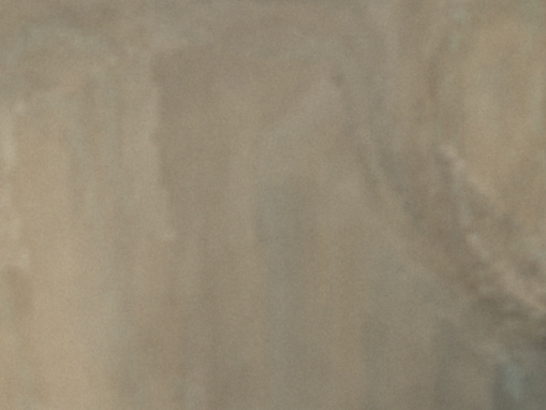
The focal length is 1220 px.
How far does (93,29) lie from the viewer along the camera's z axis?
0.075 meters

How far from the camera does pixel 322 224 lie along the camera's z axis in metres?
0.079

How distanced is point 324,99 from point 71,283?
0.081ft

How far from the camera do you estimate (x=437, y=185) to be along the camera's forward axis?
0.076m

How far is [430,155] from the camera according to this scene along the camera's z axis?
7.5cm

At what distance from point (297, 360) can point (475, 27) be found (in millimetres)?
28

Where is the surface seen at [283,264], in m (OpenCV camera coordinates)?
(0.001, 0.004, 0.080)

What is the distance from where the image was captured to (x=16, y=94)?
81mm

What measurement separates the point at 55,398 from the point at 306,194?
0.029 m

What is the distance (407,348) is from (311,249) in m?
0.010

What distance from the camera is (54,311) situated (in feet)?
0.293

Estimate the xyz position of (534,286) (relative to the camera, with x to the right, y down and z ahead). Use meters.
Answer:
(0.016, 0.005, 0.073)

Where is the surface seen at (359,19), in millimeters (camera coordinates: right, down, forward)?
(5, -11, 71)

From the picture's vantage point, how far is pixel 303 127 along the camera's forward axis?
0.075 m

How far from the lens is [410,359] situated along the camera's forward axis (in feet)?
0.275

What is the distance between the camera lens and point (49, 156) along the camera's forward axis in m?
0.083
